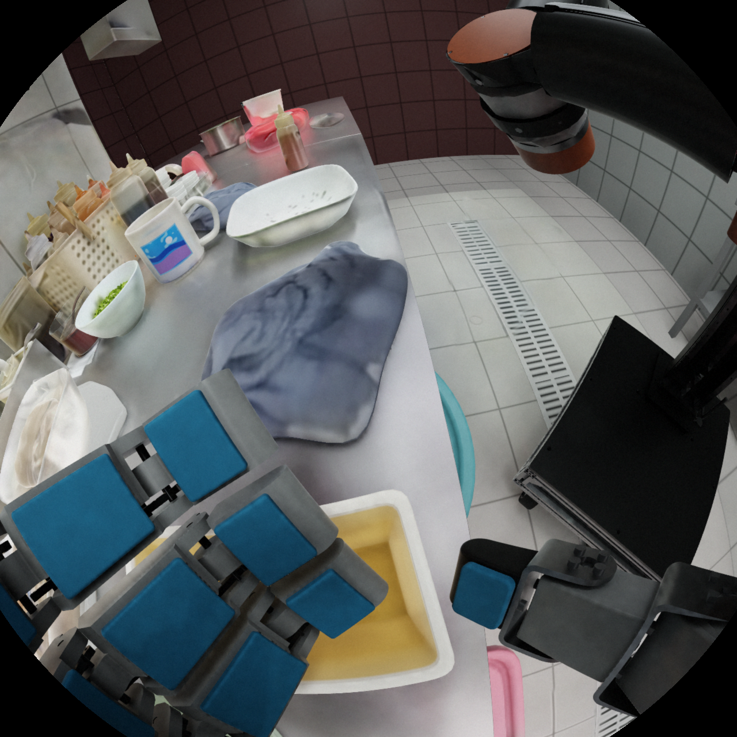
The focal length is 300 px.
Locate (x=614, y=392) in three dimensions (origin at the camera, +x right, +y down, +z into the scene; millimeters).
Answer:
(590, 57, 559)

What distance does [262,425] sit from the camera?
0.239ft

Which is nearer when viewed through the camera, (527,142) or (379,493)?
(379,493)

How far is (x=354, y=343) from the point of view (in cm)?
18.8

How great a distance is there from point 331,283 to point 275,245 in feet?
0.49

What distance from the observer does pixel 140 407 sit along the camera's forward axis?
0.714 ft

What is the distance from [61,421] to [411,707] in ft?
1.04

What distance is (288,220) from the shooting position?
0.26m

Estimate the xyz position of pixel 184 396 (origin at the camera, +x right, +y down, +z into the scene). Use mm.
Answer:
(-44, 7, 63)

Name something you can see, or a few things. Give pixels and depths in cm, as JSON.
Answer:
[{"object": "white mug", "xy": [167, 258], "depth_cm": 29.9}, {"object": "sauce squeeze bottle", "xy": [287, 143], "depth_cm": 42.2}, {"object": "white dish", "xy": [320, 202], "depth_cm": 35.0}, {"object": "blue grey cloth", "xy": [349, 328], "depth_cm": 19.1}]

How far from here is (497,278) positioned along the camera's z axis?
133.3 centimetres

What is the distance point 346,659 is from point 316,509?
0.240 ft

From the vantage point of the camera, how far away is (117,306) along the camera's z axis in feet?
0.79

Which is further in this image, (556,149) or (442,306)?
(442,306)

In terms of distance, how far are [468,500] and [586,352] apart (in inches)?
45.01

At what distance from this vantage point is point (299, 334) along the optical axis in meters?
0.19

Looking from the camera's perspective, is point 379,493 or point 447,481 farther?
point 447,481

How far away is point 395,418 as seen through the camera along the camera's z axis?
17.7 cm
